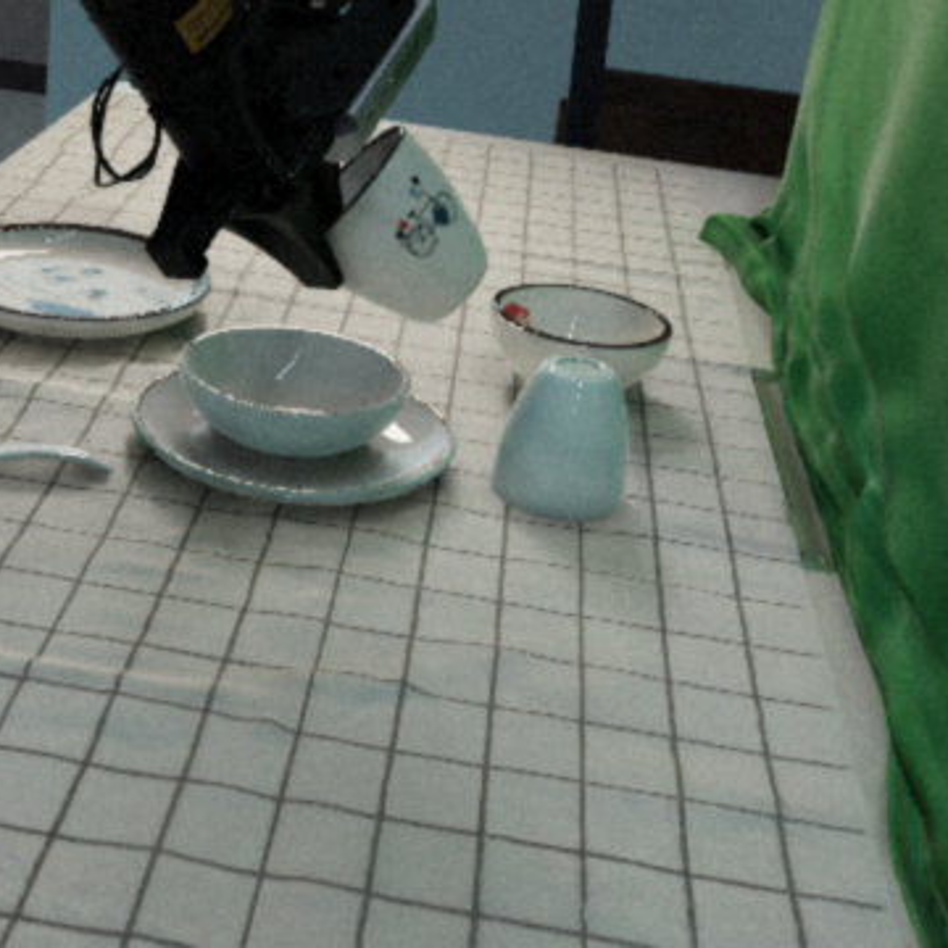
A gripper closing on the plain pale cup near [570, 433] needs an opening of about 0.07 metres.
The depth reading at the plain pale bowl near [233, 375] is 0.97 metres.
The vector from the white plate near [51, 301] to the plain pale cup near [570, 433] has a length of 0.38 metres.
